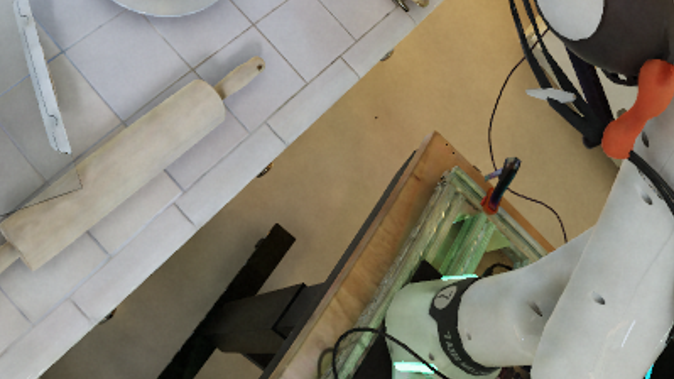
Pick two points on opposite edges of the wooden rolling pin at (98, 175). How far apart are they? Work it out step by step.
Actual span ≈ 5.6 cm
Endpoints: (86, 159), (119, 203)
Apparent span = √((119 − 86)² + (203 − 159)²) = 55 px
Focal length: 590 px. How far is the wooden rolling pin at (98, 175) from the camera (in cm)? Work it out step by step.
Depth = focal length × actual span ÷ apparent span = 590 × 5.6 ÷ 55 = 60.1 cm
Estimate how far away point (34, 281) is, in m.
0.56
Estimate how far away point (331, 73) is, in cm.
78.4
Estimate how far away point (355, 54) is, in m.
0.81
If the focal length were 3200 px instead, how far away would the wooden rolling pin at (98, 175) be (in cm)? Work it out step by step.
Depth = focal length × actual span ÷ apparent span = 3200 × 5.6 ÷ 55 = 325.8 cm
